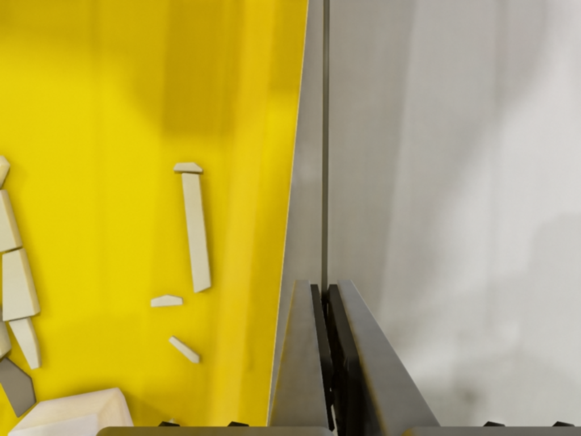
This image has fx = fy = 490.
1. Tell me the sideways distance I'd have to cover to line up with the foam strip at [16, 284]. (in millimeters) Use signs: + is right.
-113
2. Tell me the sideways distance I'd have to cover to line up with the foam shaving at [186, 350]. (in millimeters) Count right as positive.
-50
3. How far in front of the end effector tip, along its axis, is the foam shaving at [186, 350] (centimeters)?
5.7
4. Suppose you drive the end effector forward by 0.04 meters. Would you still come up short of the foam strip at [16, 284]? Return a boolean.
True
